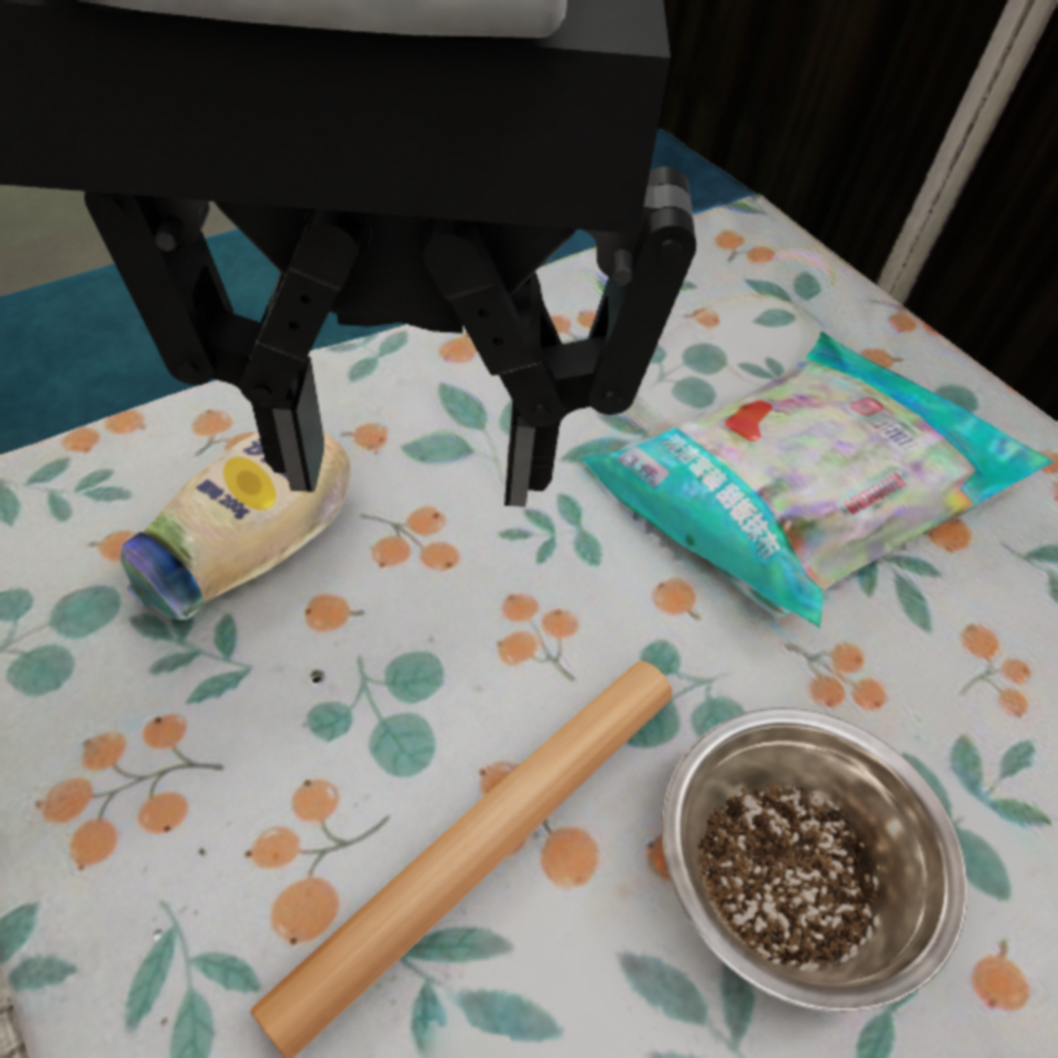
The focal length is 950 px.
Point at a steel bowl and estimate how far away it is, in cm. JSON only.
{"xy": [734, 749], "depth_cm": 45.4}
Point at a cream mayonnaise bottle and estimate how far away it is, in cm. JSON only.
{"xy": [205, 516], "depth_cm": 50.9}
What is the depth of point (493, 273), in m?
0.217
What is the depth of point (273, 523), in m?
0.515
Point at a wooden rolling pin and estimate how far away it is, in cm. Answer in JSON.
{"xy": [409, 891], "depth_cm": 41.1}
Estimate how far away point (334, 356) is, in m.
0.650
